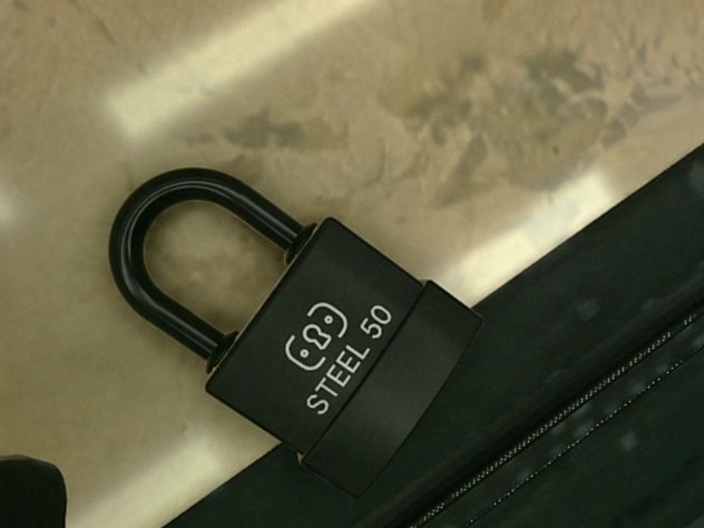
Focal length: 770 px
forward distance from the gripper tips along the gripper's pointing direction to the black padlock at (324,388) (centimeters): 9.1
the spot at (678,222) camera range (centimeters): 25.0
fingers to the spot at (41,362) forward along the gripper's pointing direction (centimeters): 10.2
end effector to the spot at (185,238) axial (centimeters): 12.1
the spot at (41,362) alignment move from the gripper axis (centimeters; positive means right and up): [-9.7, -4.4]
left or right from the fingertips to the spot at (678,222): right
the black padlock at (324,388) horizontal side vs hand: left
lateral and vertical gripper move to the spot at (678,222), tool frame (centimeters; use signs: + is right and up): [8.3, -3.0]
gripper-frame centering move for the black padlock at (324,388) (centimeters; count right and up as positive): [-2.4, -4.5]
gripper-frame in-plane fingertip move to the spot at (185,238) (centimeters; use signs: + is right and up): [-6.2, -1.8]
